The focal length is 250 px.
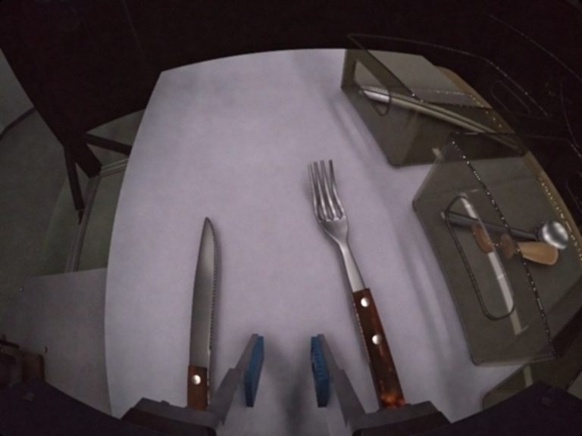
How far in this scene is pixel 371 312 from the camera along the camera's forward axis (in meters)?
0.144

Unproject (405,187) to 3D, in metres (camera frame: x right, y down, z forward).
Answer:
(0.103, -0.028, 0.209)

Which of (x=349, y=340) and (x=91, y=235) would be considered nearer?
(x=349, y=340)

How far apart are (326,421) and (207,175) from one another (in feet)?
0.700

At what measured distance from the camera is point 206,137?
0.242 meters

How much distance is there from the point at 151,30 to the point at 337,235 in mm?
1492

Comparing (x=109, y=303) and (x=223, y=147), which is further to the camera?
(x=223, y=147)

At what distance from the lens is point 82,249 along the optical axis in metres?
0.859

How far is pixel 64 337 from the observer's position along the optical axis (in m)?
0.301

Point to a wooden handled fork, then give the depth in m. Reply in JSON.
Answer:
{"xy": [389, 386], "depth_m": 0.119}

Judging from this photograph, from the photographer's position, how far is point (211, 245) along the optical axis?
0.174 m

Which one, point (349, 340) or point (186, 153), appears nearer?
point (349, 340)

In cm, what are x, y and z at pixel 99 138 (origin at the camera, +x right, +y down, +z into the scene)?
(-100.3, -41.5, 99.3)

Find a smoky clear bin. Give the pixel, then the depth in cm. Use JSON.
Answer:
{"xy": [425, 122], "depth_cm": 16.7}

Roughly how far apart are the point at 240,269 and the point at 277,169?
0.094 meters

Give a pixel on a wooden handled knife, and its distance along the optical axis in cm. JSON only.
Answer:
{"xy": [201, 329], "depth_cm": 14.2}

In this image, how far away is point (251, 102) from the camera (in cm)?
27.4

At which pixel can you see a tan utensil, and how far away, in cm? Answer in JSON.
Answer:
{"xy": [549, 256], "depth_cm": 14.6}

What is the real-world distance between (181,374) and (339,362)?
10.3 cm

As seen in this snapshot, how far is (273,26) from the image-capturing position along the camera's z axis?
0.958m

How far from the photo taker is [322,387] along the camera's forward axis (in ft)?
0.282
